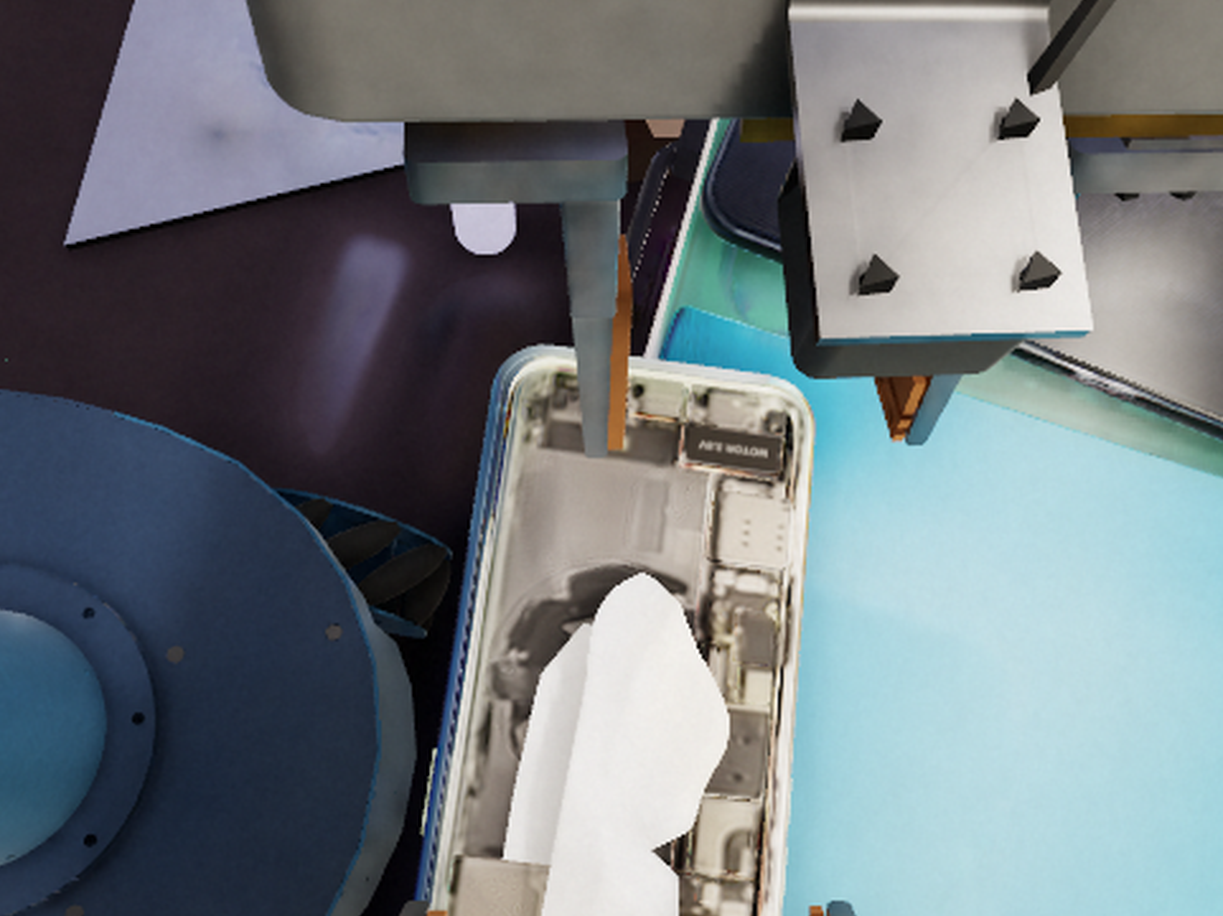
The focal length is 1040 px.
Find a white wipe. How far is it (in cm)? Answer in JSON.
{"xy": [629, 744], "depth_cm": 20.4}
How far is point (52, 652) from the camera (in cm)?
70.3
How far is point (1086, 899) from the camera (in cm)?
22.2
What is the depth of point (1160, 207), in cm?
25.5
